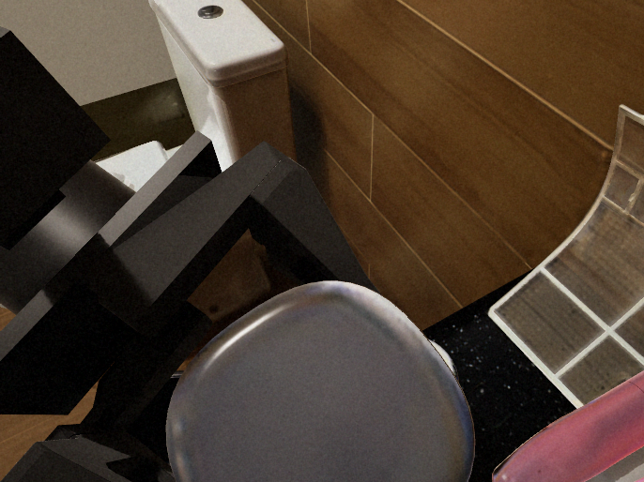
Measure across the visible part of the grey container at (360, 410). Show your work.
Physical size ≈ 6.5 cm
Opposite edges: (168, 410), (470, 410)
Size in the image = 470 - 168 = 302 px
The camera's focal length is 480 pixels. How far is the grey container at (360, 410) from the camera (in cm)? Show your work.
Depth = focal length · physical size / size in the image = 480 · 6.5 / 302 = 10.3 cm
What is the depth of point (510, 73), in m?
0.495
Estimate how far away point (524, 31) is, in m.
0.458
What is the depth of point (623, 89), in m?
0.396
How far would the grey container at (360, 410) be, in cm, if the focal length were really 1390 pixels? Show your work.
Depth = focal length · physical size / size in the image = 1390 · 6.5 / 302 = 29.9 cm
